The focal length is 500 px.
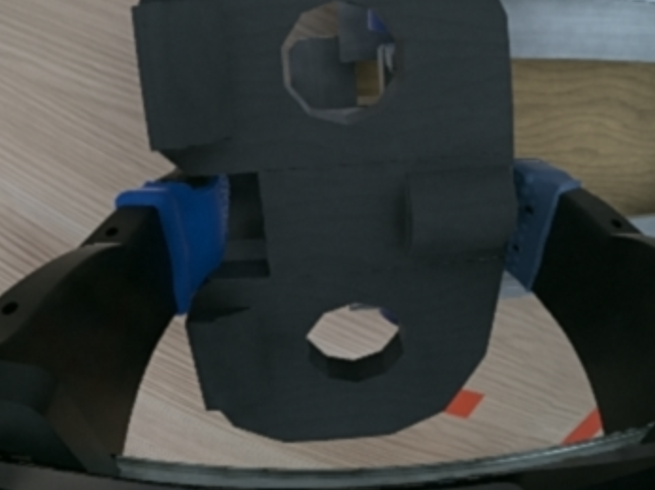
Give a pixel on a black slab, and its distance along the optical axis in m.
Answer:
(302, 195), 0.107 m

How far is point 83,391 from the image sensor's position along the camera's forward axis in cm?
7.4

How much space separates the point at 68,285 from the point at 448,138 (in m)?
0.080

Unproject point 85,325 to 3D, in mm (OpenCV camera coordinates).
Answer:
(-39, 14, 74)

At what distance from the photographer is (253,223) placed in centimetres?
13.6

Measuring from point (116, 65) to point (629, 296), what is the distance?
0.204m

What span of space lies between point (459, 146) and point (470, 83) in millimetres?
14

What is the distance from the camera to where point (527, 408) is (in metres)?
0.266

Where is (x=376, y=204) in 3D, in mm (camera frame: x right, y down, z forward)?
(11, -9, 109)

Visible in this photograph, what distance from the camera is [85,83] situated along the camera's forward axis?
194 millimetres

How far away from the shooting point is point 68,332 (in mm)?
69

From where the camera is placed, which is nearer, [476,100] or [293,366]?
[476,100]

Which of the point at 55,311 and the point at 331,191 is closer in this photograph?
the point at 55,311

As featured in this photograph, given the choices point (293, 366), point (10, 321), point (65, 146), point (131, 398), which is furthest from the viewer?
point (65, 146)

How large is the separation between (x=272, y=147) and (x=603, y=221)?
0.233 feet

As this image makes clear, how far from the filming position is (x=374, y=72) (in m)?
0.180

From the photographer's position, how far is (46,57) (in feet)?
0.620

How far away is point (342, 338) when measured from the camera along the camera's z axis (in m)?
0.246
